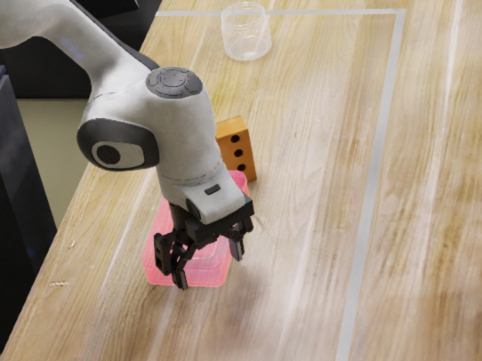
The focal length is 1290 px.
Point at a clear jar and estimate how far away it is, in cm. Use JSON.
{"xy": [245, 23], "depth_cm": 230.6}
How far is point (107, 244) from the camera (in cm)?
195.1
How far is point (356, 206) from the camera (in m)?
1.921
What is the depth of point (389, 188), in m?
1.939
